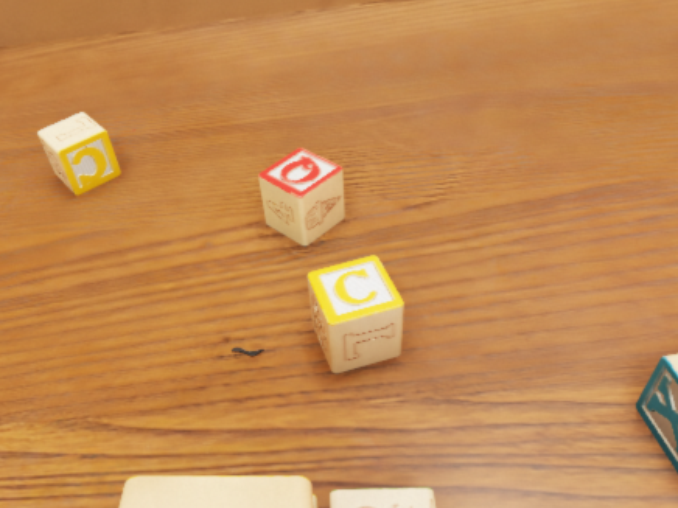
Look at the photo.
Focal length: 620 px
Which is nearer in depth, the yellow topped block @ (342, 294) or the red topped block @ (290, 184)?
The yellow topped block
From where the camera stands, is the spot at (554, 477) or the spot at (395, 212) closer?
The spot at (554, 477)
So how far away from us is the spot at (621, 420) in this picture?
22cm
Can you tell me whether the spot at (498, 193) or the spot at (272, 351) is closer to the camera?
The spot at (272, 351)
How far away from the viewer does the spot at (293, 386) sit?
24cm
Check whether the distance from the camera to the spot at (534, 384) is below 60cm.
Yes
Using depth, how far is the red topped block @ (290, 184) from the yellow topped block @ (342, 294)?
8cm
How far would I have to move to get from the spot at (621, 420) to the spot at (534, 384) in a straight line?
3cm
